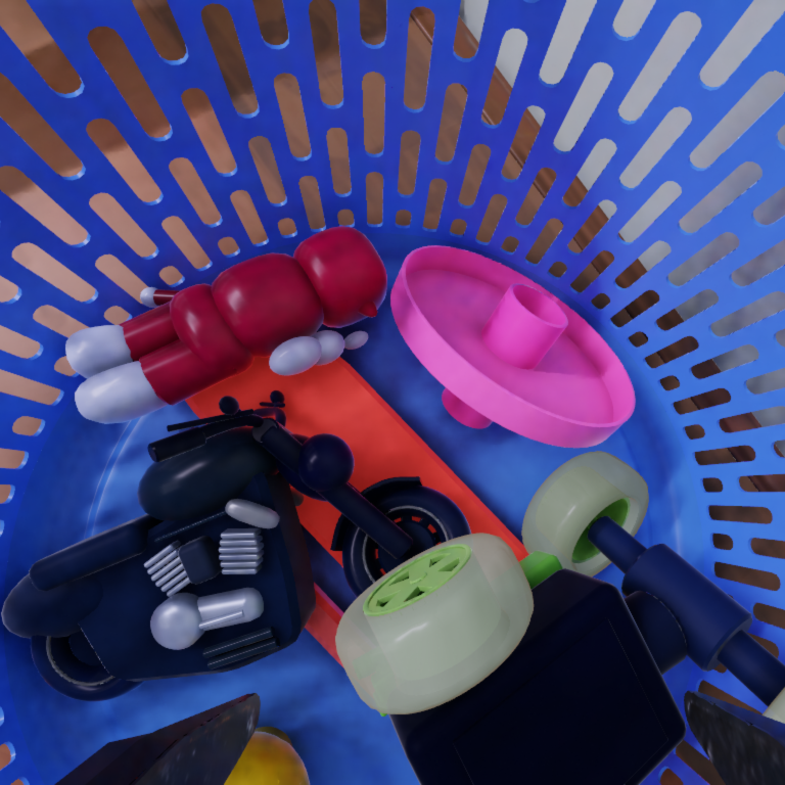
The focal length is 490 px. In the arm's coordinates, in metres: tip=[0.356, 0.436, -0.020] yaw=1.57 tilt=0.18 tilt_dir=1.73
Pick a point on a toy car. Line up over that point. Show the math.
Toy car: pixel (514, 642)
Where the gripper would land: (455, 651)
Offset right in the picture ≈ 0.021 m
Offset up in the picture ≈ -0.001 m
Picture right, in the arm's axes = (cos(yaw), sin(yaw)) = (cos(1.57), sin(1.57)) = (0.001, 1.000)
Picture up, in the arm's axes = (-sin(yaw), cos(yaw)) = (-1.000, 0.001)
Move = offset right × picture right + offset up × picture up = 0.021 × (0.001, 1.000) + (-0.001) × (-1.000, 0.001) = (0.001, 0.021) m
New position = tip + move = (0.356, 0.436) + (0.001, 0.021) = (0.357, 0.457) m
Distance to move = √(0.001² + 0.021²) = 0.021 m
Lined up already (within 0.02 m)? 0.021 ≥ 0.02, so no
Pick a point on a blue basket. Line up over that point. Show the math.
Blue basket: pixel (86, 498)
Where the gripper would land: (455, 651)
Offset right in the picture ≈ -0.175 m
Offset up in the picture ≈ 0.042 m
Picture right, in the arm's axes = (cos(yaw), sin(yaw)) = (cos(1.57), sin(1.57)) = (0.001, 1.000)
Picture up, in the arm's axes = (-sin(yaw), cos(yaw)) = (-1.000, 0.001)
Move = offset right × picture right + offset up × picture up = -0.175 × (0.001, 1.000) + 0.042 × (-1.000, 0.001) = (-0.042, -0.175) m
New position = tip + move = (0.356, 0.436) + (-0.042, -0.175) = (0.314, 0.261) m
Distance to move = √((-0.042)² + (-0.175)²) = 0.180 m
Lined up already (within 0.02 m)? 0.180 ≥ 0.02, so no
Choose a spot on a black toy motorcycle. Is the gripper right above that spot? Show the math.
Black toy motorcycle: pixel (213, 488)
Where the gripper would land: (455, 651)
Offset right in the picture ≈ -0.092 m
Offset up in the picture ≈ 0.048 m
Picture right, in the arm's axes = (cos(yaw), sin(yaw)) = (cos(1.57), sin(1.57)) = (0.001, 1.000)
Picture up, in the arm's axes = (-sin(yaw), cos(yaw)) = (-1.000, 0.001)
Move = offset right × picture right + offset up × picture up = -0.092 × (0.001, 1.000) + 0.048 × (-1.000, 0.001) = (-0.048, -0.092) m
New position = tip + move = (0.356, 0.436) + (-0.048, -0.092) = (0.308, 0.344) m
Distance to move = √((-0.048)² + (-0.092)²) = 0.104 m
Lined up (within 0.02 m)? 0.104 ≥ 0.02, so no
